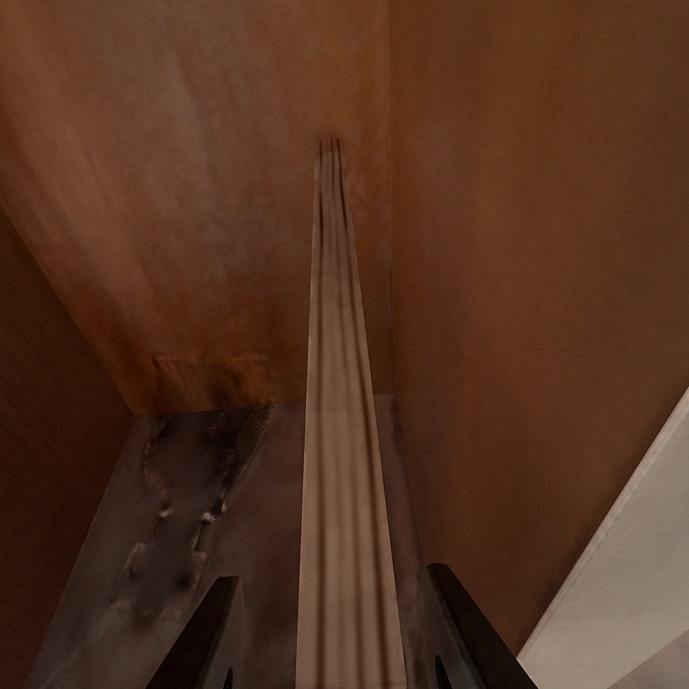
Input: Camera distance of the spot at (553, 524) (cm)? No need to be exact. Digits only.
Output: 8
Input: camera to the light brown board located at (365, 641) distance pls
[cm] No need to be exact. Digits only.
Output: 7
Input: Order the spot at (63, 288) and the spot at (529, 299) by distance to the camera: which is closest?
Output: spot at (529, 299)
Input: Range to the spot at (637, 676) (cm)? No need to be exact. Digits only.
Output: 13
